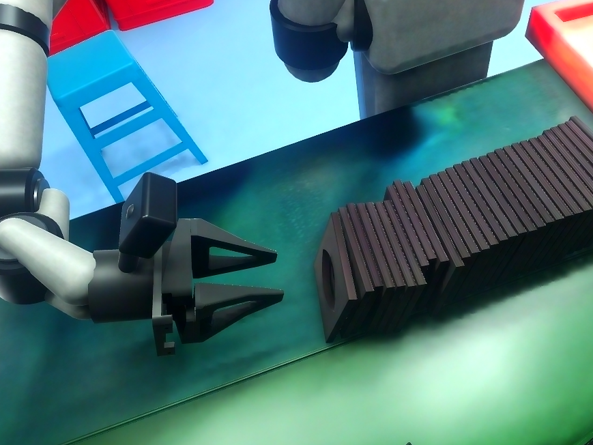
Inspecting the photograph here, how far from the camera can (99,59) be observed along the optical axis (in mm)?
1475

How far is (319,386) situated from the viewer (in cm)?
40.3

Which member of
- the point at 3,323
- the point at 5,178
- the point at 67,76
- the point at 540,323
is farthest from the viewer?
the point at 67,76

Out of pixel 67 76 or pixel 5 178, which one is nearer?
pixel 5 178

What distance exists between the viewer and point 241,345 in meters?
0.440

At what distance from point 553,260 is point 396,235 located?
168 millimetres

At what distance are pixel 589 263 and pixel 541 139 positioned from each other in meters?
0.131

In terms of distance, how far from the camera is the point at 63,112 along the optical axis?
4.669ft

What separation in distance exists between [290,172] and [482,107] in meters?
0.264

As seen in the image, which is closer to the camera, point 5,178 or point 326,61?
point 5,178

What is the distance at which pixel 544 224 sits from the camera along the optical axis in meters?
0.352

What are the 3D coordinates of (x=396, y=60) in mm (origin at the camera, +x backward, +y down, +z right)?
(-511, -192, 118)

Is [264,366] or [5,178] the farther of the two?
[264,366]

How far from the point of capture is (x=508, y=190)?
37.8cm

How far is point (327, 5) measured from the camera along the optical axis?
47.3cm

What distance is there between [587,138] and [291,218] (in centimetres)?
31.1

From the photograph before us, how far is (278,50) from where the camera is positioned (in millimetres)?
546

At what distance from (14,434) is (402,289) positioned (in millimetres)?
395

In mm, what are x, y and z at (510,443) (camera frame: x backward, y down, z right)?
(-347, 178, 173)

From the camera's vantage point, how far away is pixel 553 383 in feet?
1.196

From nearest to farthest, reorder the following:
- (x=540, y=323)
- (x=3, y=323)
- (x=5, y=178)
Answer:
(x=5, y=178), (x=540, y=323), (x=3, y=323)

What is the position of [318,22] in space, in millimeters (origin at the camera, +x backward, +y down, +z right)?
(-491, -225, 25)

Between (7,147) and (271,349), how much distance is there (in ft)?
0.948
